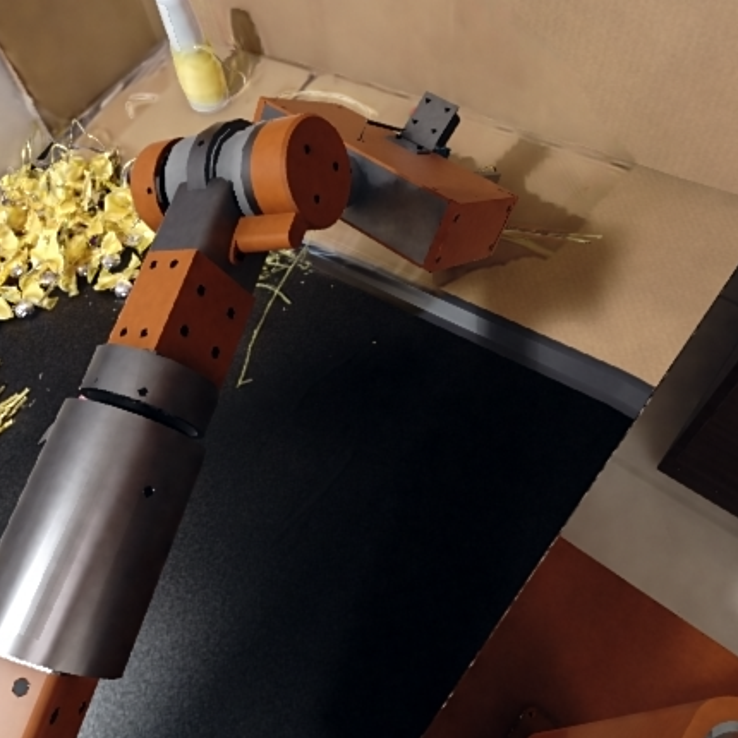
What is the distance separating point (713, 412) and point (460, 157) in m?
0.611

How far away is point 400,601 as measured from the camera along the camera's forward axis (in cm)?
46.2

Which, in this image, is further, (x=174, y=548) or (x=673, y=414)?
(x=673, y=414)

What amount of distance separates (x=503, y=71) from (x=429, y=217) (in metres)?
0.246

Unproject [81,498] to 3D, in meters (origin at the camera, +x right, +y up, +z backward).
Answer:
(-0.096, -0.043, -0.236)

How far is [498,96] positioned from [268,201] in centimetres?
39.7

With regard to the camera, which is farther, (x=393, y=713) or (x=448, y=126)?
(x=448, y=126)

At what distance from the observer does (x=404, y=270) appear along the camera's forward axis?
1.869 ft

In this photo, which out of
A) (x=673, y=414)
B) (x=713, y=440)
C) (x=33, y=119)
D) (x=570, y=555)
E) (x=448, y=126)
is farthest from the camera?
(x=673, y=414)

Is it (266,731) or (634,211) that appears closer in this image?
(266,731)

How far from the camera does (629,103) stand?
0.551 m

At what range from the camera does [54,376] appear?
0.564 meters

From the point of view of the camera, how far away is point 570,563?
0.927 metres

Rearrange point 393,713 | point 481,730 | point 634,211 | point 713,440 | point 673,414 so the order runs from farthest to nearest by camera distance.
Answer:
1. point 673,414
2. point 713,440
3. point 481,730
4. point 634,211
5. point 393,713

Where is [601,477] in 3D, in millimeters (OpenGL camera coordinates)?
(394, -184, -1244)

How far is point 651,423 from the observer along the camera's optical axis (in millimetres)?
1282

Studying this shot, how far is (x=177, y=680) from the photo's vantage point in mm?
451

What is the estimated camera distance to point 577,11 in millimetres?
509

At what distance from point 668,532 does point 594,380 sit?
0.793 metres

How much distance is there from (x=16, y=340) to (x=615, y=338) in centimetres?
47.4

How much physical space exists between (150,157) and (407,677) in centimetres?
33.2

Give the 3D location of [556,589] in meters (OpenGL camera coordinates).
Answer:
(0.234, -0.275, -0.914)

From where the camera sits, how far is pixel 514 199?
1.510 ft
